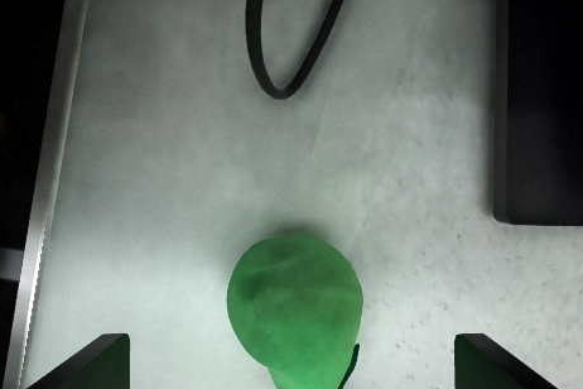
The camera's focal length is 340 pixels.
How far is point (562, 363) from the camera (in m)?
0.187
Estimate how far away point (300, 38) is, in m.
0.189
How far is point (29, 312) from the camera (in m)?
0.184
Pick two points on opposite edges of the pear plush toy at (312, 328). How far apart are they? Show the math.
True size ≈ 5.1 cm
Edge pixels: (262, 364), (363, 293)
Size in the image = √((363 − 262)² + (364 − 293)²) = 123 px
